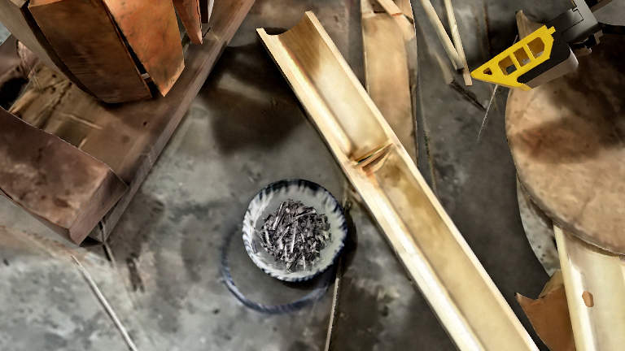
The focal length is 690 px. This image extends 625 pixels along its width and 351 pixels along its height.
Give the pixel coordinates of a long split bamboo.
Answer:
[341,123]

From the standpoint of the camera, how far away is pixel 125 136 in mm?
583

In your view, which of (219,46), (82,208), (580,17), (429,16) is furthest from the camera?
(429,16)

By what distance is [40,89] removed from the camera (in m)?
0.589

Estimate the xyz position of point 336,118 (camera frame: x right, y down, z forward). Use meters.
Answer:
(0.021, -0.051, 0.619)

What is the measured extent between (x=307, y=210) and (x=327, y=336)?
108 millimetres

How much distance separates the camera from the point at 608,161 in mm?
577

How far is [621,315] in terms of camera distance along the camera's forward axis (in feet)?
1.791

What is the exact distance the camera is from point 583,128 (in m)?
0.586

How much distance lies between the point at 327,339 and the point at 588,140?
276 mm

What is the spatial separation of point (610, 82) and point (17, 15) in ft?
1.539

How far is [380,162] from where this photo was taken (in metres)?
0.605

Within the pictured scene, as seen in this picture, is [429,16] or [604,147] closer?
[604,147]

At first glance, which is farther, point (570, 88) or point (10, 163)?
point (570, 88)

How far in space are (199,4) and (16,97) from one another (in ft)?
0.600

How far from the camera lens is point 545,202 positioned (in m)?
0.569

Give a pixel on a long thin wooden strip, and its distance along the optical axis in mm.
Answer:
[447,48], 655 mm

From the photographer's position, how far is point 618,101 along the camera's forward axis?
0.590 metres

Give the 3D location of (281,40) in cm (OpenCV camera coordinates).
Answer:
(-2.9, -12.6, 64.5)
